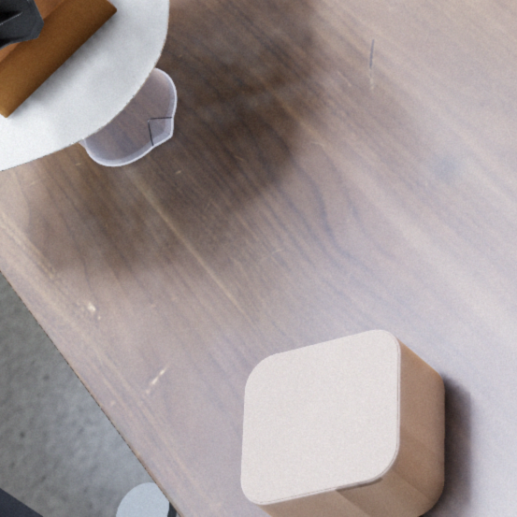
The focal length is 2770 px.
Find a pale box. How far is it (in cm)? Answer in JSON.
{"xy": [374, 409], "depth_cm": 155.0}
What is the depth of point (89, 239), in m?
1.832
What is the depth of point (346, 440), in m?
1.551
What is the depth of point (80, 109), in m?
1.753
